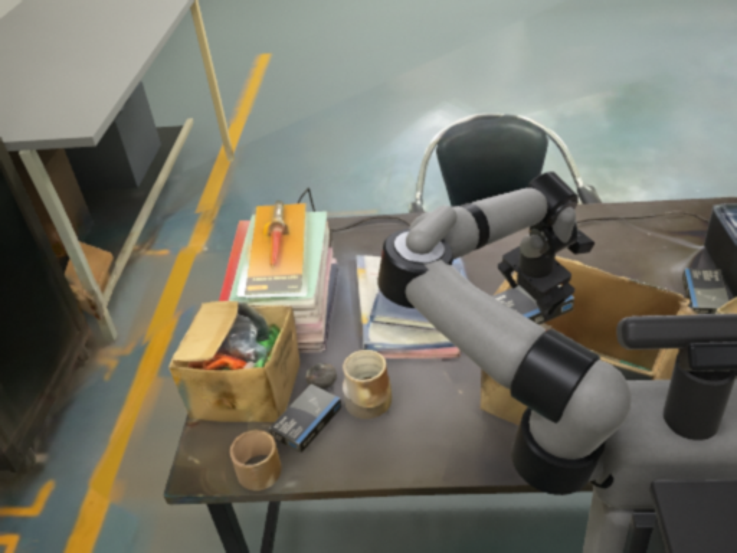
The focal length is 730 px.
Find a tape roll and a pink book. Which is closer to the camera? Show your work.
Tape roll: at (364, 393), depth ≈ 142.3 cm
Pink book: at (431, 352), depth ≈ 160.0 cm
Comparison: 142.3 < 160.0
Closer to the camera: tape roll
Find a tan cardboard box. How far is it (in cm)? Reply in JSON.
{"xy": [264, 383], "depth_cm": 141.5}
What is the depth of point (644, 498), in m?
0.854
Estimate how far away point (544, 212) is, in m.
1.039
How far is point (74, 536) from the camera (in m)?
2.218
